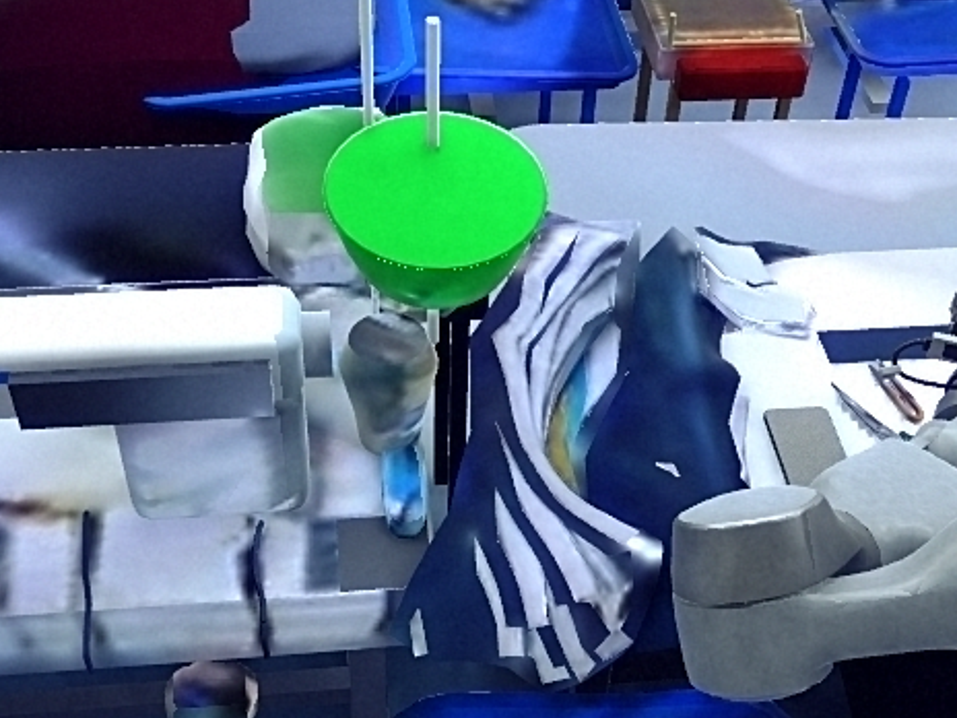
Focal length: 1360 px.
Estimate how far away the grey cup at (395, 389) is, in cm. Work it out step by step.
Actual size ≈ 14.8 cm
Edges: (373, 313), (412, 444)
Apparent size = sqrt((412 - 373)^2 + (444 - 313)^2) = 137 px
Depth = focal length * actual size / apparent size = 1360 * 14.8 / 137 = 146.9 cm
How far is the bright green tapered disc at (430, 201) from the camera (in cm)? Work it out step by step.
Actual size ≈ 22.9 cm
Edges: (346, 138), (515, 265)
Apparent size = sqrt((515 - 346)^2 + (265 - 138)^2) = 211 px
Depth = focal length * actual size / apparent size = 1360 * 22.9 / 211 = 147.6 cm
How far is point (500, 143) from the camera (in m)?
1.43
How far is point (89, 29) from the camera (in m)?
2.29
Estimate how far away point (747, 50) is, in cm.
259.2
